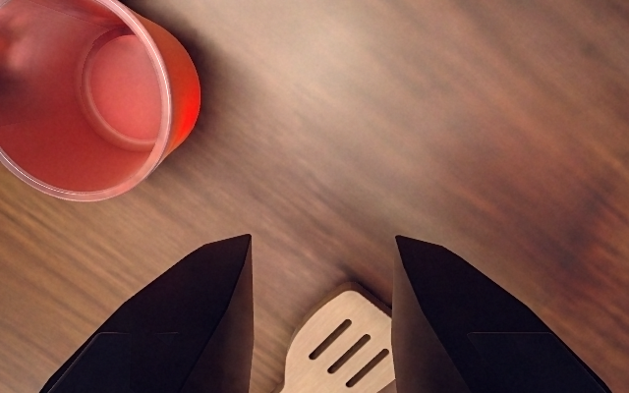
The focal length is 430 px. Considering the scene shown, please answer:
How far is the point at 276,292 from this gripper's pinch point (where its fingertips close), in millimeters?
90

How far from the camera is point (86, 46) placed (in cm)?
15.0

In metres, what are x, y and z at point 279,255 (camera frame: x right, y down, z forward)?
(-0.014, 0.024, 0.172)

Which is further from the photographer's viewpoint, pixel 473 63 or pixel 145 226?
pixel 145 226

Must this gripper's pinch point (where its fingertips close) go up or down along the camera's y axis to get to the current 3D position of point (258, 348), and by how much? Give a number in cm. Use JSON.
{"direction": "down", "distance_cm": 4.6}

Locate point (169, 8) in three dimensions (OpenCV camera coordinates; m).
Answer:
(-0.050, -0.065, 0.149)

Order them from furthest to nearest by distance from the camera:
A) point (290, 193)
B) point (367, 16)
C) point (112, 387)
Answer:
point (290, 193) > point (367, 16) > point (112, 387)

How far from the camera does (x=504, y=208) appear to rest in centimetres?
15.7

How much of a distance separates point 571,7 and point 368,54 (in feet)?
0.21

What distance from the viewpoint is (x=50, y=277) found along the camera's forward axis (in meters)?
0.19

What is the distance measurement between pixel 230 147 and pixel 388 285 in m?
0.08

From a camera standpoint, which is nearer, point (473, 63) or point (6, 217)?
point (473, 63)

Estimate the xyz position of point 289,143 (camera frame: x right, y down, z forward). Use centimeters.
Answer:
(-0.9, -1.9, 15.8)

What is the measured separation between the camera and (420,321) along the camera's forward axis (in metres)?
0.06

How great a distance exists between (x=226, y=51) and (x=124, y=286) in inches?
4.19

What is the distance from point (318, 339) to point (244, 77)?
10.3 cm

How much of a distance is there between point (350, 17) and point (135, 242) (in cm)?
12.0

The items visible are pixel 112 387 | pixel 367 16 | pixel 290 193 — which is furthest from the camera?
pixel 290 193

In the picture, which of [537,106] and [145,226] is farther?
[145,226]

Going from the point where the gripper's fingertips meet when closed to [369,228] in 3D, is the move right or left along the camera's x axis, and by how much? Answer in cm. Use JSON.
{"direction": "right", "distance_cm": 1.9}

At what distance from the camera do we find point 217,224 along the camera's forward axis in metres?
0.17

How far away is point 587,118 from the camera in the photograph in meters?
0.14

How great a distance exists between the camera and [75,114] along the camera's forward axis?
0.15 meters

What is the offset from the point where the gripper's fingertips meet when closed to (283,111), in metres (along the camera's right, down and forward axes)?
(-0.012, -0.049, 0.064)

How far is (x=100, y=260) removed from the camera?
181 mm

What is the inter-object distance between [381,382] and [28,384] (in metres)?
0.17

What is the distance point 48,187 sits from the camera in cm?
12.5
